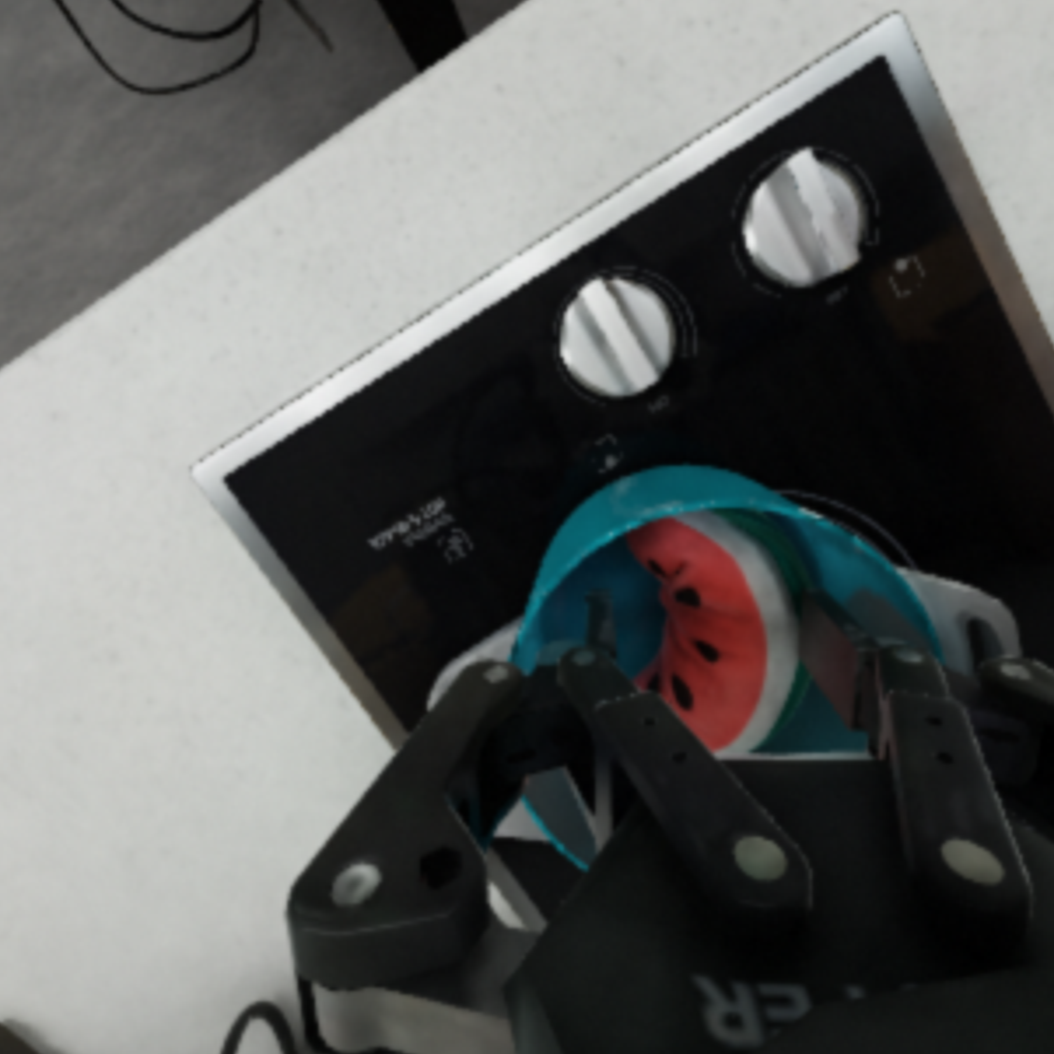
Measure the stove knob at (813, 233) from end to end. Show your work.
Real size ≈ 4.1 cm
Edges: (761, 182), (847, 267)
Size in the image = √((847 - 761)² + (267 - 182)²) = 121 px
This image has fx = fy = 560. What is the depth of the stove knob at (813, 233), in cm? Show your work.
Depth = focal length × real size / size in the image = 560 × 4.1 / 121 = 19.0 cm
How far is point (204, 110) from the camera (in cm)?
99.8
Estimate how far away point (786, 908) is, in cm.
6.1
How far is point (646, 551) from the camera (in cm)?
17.6
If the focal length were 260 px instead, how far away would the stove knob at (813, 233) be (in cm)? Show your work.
Depth = focal length × real size / size in the image = 260 × 4.1 / 121 = 8.8 cm
